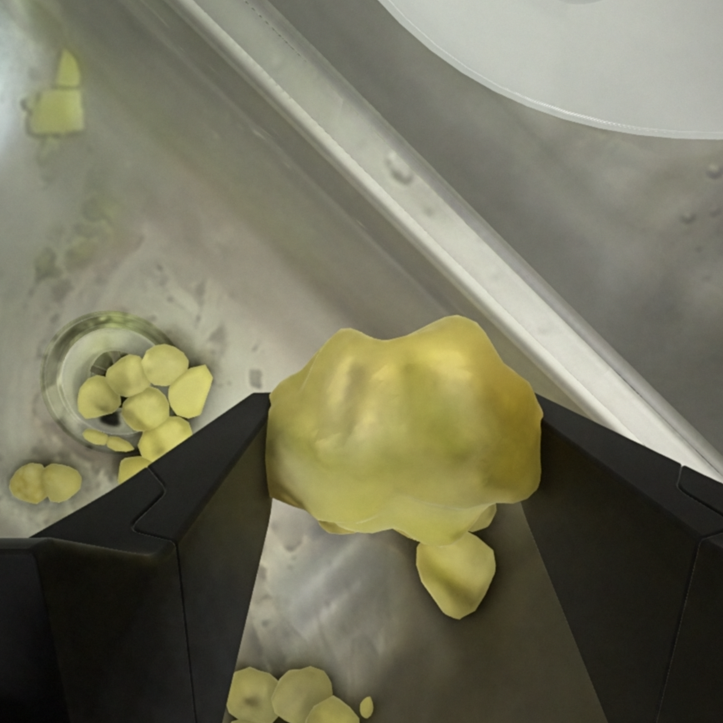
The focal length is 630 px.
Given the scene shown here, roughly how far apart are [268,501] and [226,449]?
2.0cm

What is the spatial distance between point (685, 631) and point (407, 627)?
0.297 metres

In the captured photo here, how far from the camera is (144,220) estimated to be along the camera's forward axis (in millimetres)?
322

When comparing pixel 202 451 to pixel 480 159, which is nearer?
pixel 202 451

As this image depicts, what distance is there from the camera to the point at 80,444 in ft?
1.144

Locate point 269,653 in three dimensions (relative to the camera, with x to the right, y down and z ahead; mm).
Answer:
(-53, 166, 373)

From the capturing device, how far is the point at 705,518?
2.68 inches

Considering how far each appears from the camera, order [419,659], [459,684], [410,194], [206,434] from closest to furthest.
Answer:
[206,434] < [410,194] < [459,684] < [419,659]

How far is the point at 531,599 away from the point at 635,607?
0.237 meters

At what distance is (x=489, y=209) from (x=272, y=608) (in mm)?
253

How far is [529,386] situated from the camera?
96 millimetres

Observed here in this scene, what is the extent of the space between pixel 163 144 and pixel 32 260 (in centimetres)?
9.5

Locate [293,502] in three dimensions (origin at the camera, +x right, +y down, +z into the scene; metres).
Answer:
(-0.011, 0.022, 0.101)

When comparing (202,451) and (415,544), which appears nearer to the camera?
(202,451)

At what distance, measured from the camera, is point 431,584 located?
332 millimetres

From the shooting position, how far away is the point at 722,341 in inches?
11.97

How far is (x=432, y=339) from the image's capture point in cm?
8.6

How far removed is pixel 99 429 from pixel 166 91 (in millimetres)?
186

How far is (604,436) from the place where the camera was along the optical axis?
0.298 ft

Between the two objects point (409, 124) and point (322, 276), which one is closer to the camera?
point (409, 124)

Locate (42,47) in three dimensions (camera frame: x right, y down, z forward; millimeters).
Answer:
(-160, -157, 297)

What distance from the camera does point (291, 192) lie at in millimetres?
293

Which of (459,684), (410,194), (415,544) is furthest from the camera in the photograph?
(415,544)
